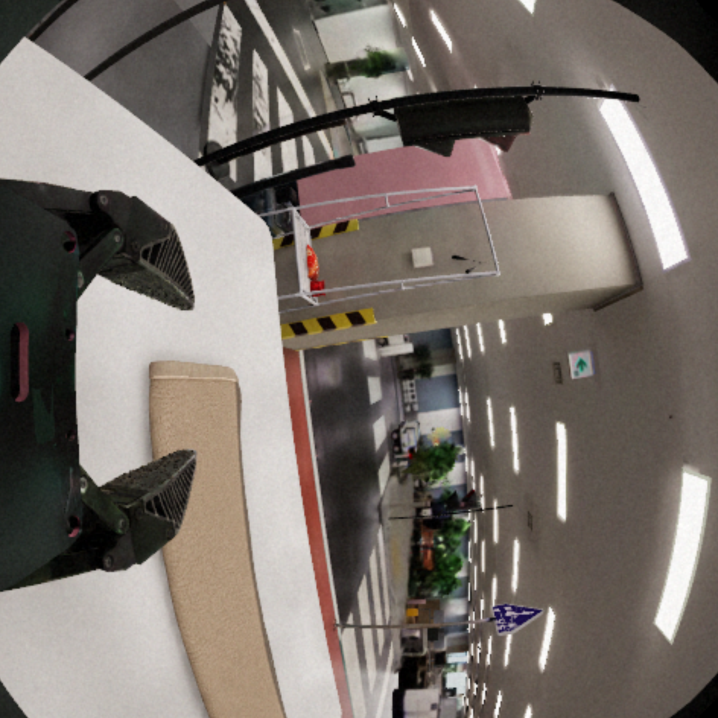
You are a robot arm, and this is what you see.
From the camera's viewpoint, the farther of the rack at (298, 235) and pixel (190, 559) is the rack at (298, 235).
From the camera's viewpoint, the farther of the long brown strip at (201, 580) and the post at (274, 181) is the post.
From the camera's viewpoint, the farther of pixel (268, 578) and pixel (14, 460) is pixel (268, 578).
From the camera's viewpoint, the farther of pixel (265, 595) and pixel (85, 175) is pixel (265, 595).
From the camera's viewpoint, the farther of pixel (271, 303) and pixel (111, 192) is pixel (271, 303).
